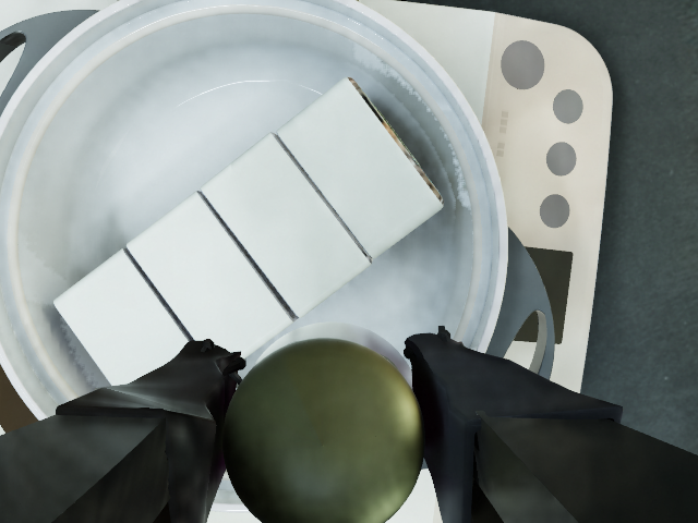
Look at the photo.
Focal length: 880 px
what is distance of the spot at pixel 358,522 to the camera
0.097 m
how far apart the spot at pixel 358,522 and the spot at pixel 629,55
0.217 m
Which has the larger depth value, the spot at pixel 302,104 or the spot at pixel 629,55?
The spot at pixel 629,55
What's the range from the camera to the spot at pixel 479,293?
0.195 m
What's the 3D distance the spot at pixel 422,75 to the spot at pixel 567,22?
0.101 m
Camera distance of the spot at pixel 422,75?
0.193 m
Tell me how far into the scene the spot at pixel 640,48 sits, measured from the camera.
0.273 m
